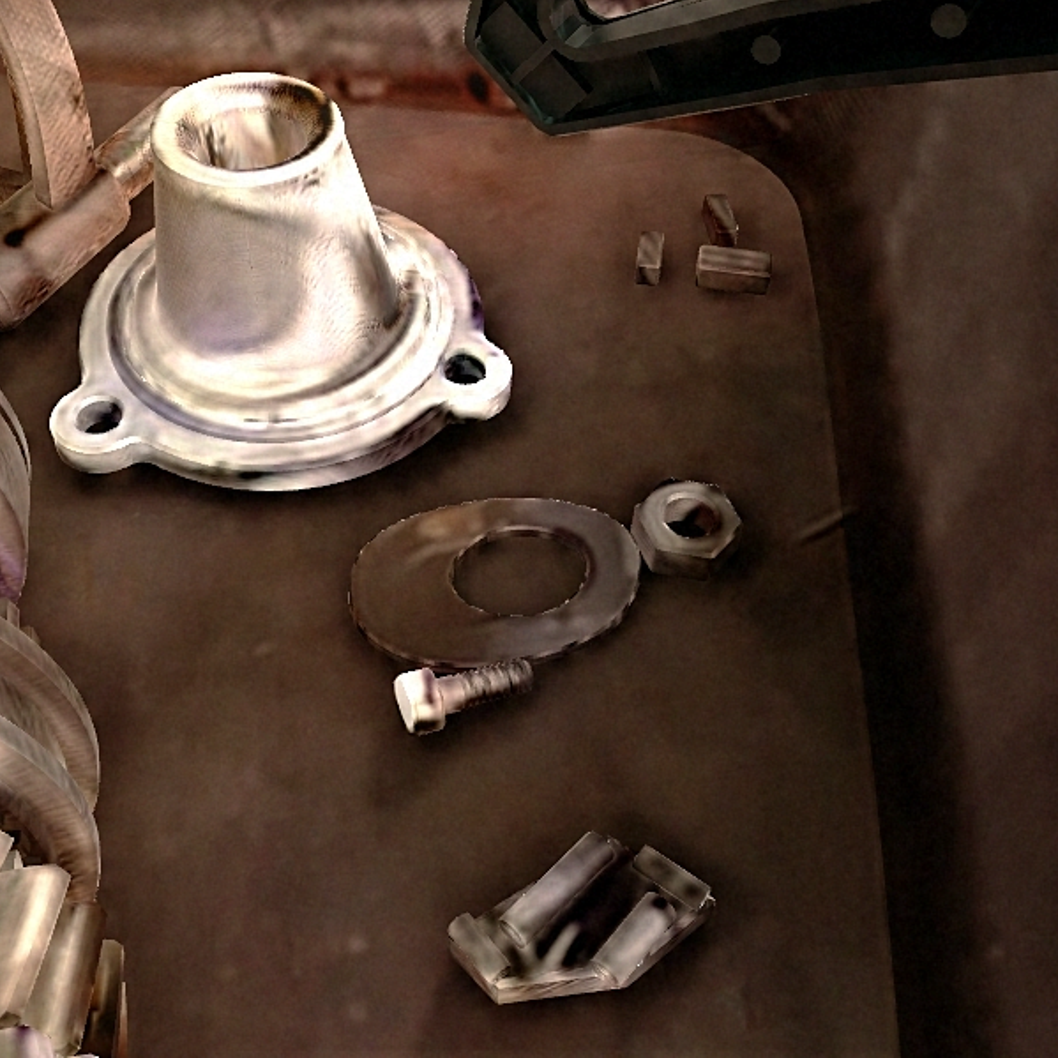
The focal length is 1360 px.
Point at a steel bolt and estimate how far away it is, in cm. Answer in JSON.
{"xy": [430, 698], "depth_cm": 21.4}
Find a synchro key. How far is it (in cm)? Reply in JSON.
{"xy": [726, 278], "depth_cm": 28.8}
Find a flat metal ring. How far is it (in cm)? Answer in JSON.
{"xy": [398, 581], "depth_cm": 23.7}
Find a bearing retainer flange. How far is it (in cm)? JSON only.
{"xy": [315, 387], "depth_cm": 24.8}
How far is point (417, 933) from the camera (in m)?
0.199
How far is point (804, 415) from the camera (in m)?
0.267
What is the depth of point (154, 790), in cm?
21.4
